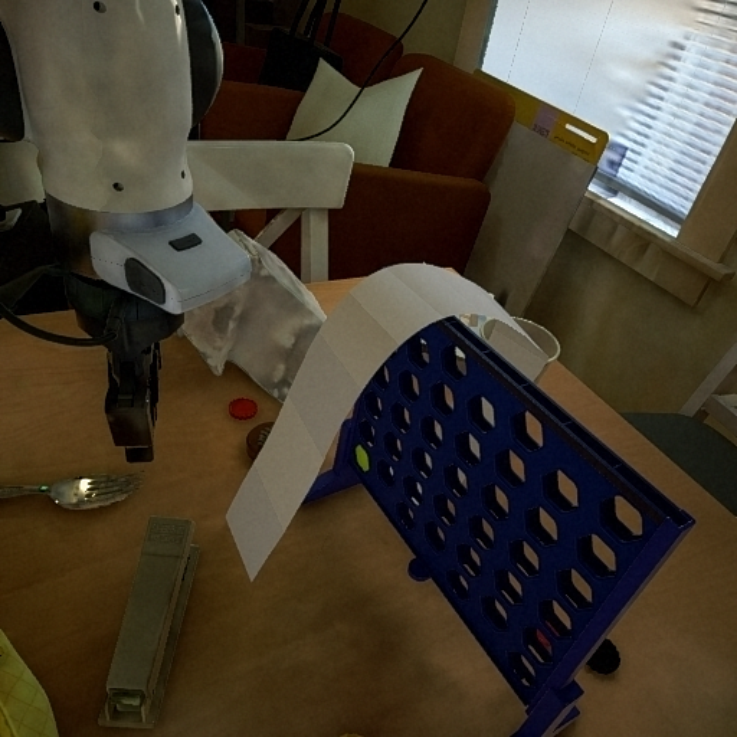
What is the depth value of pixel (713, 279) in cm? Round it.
135 centimetres
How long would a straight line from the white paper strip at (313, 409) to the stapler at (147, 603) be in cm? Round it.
18 centimetres
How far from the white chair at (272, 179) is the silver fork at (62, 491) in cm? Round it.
55 centimetres
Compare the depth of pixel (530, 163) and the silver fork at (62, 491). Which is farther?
Pixel (530, 163)
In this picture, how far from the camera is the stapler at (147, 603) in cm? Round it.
41 centimetres
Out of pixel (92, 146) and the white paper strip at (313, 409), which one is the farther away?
The white paper strip at (313, 409)
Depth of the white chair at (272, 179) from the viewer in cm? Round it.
88 centimetres
